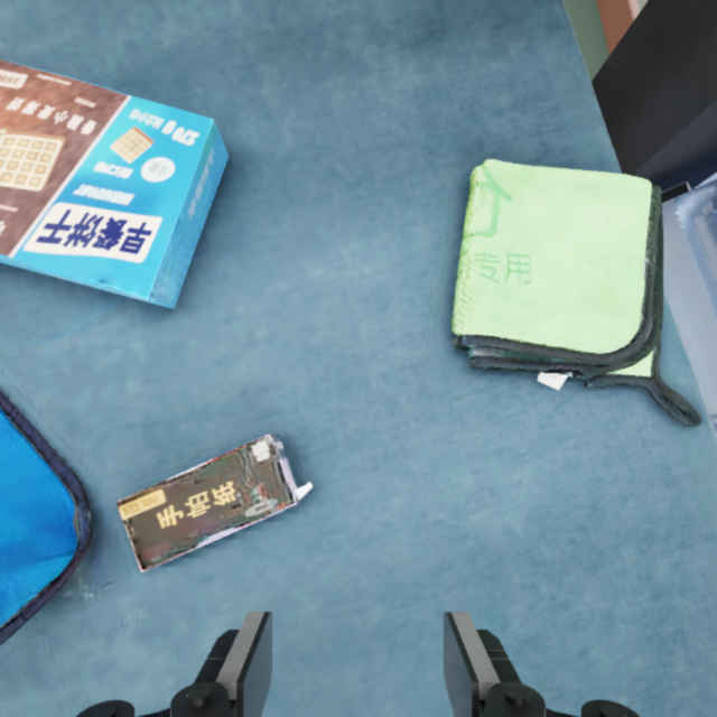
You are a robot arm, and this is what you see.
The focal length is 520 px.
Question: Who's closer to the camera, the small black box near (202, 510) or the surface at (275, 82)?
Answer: That's the small black box near (202, 510).

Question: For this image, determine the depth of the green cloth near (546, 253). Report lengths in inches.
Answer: The camera is 14.8 inches from the green cloth near (546, 253).

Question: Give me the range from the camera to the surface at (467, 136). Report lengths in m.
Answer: Roughly 0.413 meters from the viewpoint.

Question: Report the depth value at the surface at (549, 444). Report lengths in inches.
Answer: The depth is 15.0 inches.

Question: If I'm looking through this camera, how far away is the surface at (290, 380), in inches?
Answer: 15.1 inches, roughly.

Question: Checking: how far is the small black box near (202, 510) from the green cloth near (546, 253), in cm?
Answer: My estimate is 29.7 centimeters.

